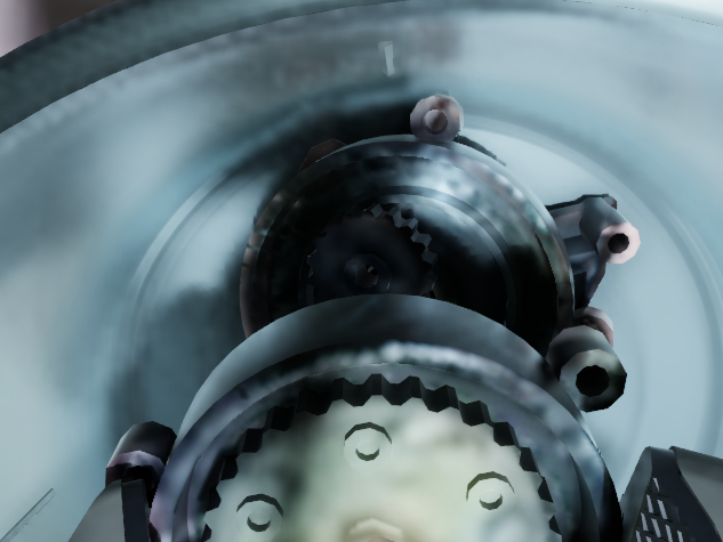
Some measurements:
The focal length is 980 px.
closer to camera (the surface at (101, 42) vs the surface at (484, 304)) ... The surface at (101, 42)
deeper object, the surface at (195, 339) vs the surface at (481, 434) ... The surface at (195, 339)
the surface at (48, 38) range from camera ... 85 mm
